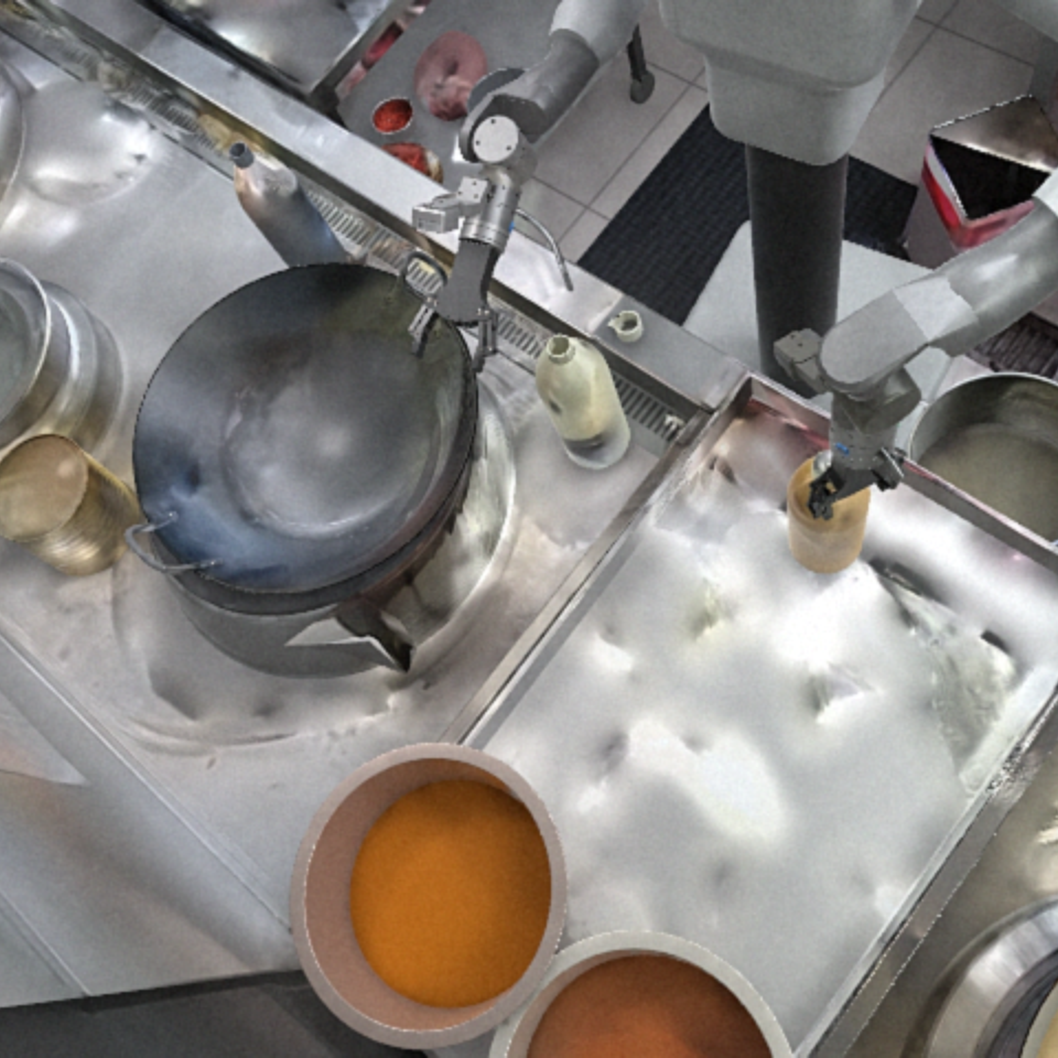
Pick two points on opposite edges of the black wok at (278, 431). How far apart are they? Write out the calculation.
Real span ≈ 45.9 cm
Edge pixels: (132, 450), (478, 407)
Span in the image = √((478 − 132)² + (450 − 407)²) = 349 px
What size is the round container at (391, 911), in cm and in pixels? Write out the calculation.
Real span ≈ 30.0 cm
Edge pixels: (428, 743), (428, 1048)
Span in the image = 1048 − 743 = 305 px
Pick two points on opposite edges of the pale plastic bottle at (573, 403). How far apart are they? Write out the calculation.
Real span ≈ 9.0 cm
Edge pixels: (548, 416), (614, 385)
Span in the image = √((614 − 548)² + (416 − 385)²) = 73 px
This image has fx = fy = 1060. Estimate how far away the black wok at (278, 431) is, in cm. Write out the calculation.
Depth = focal length × real span ÷ span in the image = 1060 × 45.9 ÷ 349 = 139.4 cm
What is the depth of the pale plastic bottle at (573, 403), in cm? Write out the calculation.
Depth = focal length × real span ÷ span in the image = 1060 × 9.0 ÷ 73 = 130.7 cm
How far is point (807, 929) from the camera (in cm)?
120.5
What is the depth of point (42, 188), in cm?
184.7
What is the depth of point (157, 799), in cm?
135.0
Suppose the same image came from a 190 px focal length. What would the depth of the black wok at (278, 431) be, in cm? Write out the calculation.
Depth = focal length × real span ÷ span in the image = 190 × 45.9 ÷ 349 = 25.0 cm
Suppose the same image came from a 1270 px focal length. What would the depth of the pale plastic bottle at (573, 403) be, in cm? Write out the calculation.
Depth = focal length × real span ÷ span in the image = 1270 × 9.0 ÷ 73 = 156.6 cm
